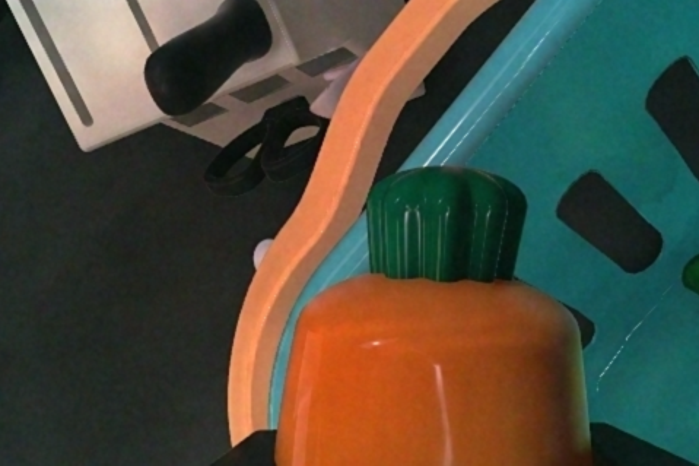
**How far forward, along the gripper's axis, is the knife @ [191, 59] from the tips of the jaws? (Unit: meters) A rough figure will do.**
0.08

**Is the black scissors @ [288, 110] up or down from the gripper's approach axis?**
up

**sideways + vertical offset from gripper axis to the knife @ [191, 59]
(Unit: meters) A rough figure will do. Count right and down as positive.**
(-0.04, -0.05)

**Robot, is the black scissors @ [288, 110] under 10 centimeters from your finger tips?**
No.

